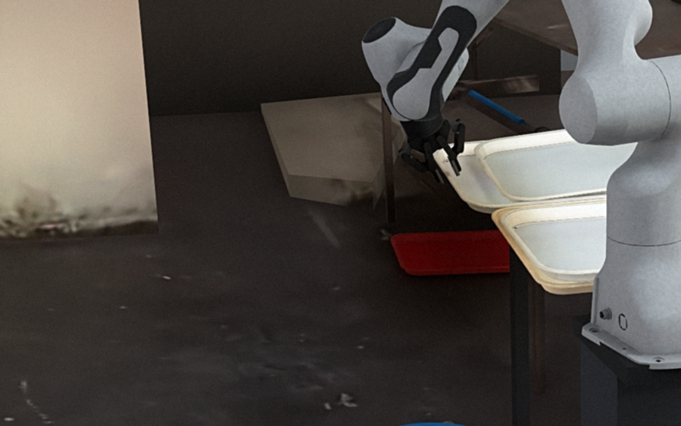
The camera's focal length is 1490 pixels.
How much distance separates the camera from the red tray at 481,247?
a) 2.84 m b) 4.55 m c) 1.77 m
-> b)
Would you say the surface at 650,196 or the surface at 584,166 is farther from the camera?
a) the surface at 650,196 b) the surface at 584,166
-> b)
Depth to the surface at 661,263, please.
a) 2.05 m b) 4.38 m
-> a)
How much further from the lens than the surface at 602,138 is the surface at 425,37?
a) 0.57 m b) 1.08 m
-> a)
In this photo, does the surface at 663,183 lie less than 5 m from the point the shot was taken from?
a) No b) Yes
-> b)
